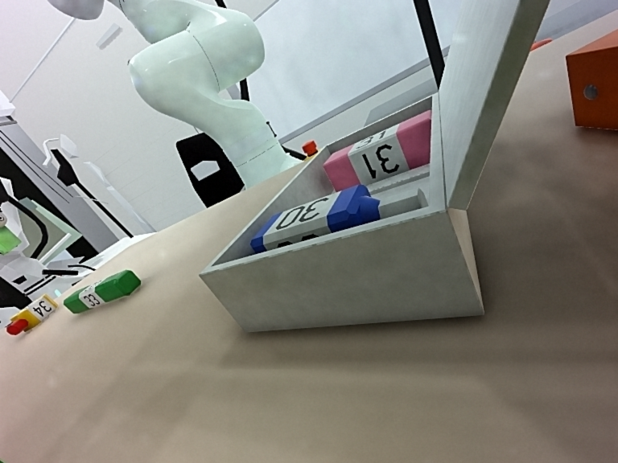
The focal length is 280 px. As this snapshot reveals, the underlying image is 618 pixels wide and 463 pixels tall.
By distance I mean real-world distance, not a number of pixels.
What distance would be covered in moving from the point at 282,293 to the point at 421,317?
3.4cm

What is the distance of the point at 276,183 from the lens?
0.301 meters

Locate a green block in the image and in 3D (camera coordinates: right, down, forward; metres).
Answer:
[125, 288], at (-0.132, 0.041, 0.202)

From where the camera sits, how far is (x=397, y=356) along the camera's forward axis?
0.190 feet

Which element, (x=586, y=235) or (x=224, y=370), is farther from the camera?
(x=224, y=370)

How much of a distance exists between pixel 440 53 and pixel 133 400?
2.254 ft

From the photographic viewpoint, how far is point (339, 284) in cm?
6.4

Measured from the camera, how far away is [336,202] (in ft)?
0.271

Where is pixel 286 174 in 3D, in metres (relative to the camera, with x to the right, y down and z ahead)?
(-0.026, -0.066, 0.324)

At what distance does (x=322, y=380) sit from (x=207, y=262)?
13.8 centimetres

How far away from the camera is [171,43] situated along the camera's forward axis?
18.76 inches

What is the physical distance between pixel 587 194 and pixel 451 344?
2.12 inches

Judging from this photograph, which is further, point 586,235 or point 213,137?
point 213,137

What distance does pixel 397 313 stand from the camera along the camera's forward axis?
6.3 centimetres

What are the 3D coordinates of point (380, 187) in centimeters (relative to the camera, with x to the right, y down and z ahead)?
(3.2, -2.0, 12.6)

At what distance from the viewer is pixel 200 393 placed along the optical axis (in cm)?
7.8

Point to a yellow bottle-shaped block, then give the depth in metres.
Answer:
(42, 308), 0.303 metres

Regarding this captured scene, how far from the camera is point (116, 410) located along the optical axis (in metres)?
0.091

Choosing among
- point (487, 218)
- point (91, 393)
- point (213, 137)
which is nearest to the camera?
point (487, 218)
